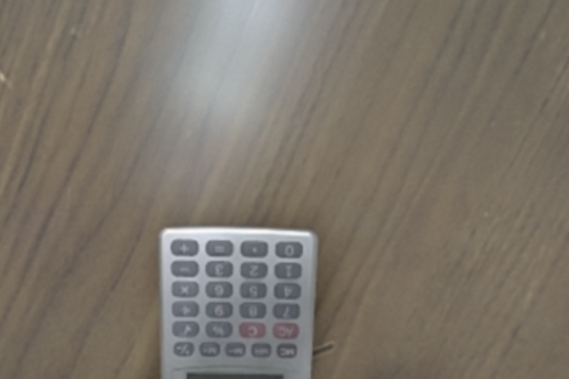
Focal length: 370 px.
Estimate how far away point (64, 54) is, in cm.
12.7
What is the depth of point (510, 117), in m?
0.132
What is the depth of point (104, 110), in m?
0.130
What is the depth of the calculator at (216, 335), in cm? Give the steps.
True size ≈ 5.6 cm
Opposite edges: (159, 335), (311, 335)
Size in the image = 311 − 159 = 152 px
Distance = focal length × true size / size in the image = 370 × 5.6 / 152 = 13.6 cm
